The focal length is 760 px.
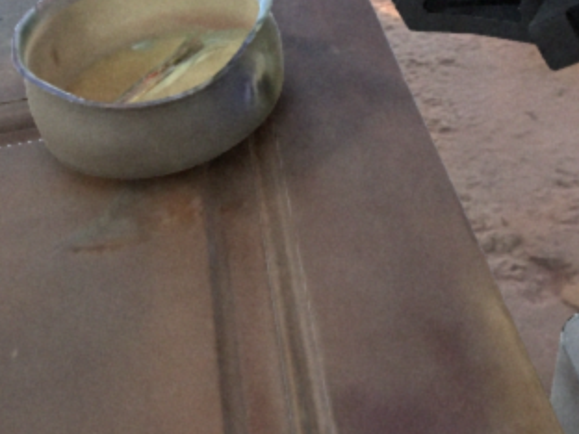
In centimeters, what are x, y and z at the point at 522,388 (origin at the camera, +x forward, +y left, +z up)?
(31.0, -9.6, -7.1)

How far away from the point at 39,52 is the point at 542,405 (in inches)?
14.64

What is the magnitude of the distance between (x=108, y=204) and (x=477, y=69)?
56.54 inches

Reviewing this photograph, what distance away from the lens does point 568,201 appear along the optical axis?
4.525 ft

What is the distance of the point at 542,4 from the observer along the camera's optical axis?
0.853ft

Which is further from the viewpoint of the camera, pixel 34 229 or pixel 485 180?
pixel 485 180

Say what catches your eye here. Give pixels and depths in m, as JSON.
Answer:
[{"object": "long thin utensil", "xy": [162, 73], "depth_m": 0.510}]

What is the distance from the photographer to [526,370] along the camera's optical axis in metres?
0.315

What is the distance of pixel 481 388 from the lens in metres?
0.313

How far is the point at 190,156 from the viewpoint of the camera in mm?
439

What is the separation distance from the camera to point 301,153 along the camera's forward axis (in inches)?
17.38

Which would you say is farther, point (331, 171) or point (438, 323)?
point (331, 171)

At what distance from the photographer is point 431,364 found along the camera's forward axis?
32.5 centimetres

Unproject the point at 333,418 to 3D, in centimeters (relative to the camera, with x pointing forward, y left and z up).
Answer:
(31.4, -1.8, -8.3)

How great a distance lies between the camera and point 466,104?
64.51 inches

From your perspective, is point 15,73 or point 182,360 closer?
point 182,360

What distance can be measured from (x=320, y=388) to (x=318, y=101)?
209mm

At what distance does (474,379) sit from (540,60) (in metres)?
1.551
